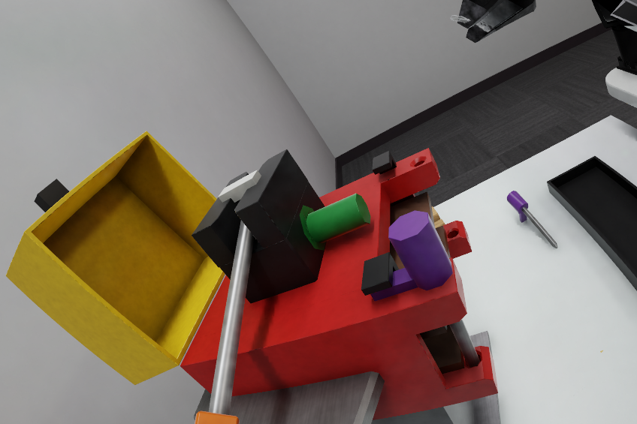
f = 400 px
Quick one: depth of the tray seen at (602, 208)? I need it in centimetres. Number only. 35.0
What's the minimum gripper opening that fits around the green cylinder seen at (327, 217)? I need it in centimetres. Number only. 1.7
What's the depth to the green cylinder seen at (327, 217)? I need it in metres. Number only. 0.201
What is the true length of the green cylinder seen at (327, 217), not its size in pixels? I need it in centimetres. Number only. 3.3
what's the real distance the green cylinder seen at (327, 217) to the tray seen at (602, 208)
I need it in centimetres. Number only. 38.2
